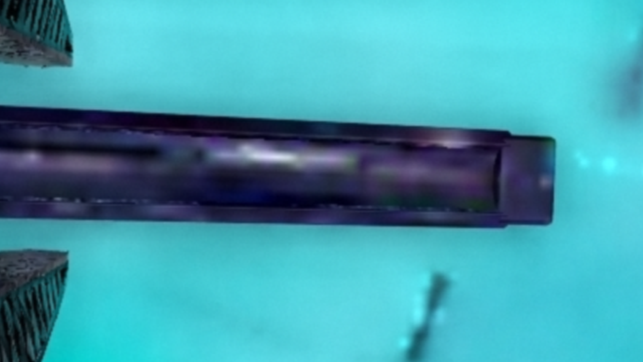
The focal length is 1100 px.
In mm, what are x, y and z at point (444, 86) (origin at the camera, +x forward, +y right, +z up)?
(253, 28, 22)

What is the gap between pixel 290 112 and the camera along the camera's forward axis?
0.24 m

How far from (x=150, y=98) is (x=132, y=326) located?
4.8 cm

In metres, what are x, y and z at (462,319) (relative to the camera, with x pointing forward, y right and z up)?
(0.256, 0.033, -0.032)

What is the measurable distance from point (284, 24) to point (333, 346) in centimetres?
7.2

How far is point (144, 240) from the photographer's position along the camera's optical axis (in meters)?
0.24

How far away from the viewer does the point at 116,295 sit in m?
0.24

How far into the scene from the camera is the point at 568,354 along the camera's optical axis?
0.862 ft

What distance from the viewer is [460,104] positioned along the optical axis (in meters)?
0.25

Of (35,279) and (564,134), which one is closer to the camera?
(35,279)

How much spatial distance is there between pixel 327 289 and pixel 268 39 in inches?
2.24

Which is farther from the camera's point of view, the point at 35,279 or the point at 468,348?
the point at 468,348

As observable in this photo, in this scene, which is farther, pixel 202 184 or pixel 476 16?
pixel 476 16

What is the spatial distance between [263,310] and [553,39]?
93mm

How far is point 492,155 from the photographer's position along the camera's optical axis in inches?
9.78

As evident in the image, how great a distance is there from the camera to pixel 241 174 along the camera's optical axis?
23.7cm

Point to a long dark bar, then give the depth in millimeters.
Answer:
[511, 177], 247 millimeters

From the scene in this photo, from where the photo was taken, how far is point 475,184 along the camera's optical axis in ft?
0.82
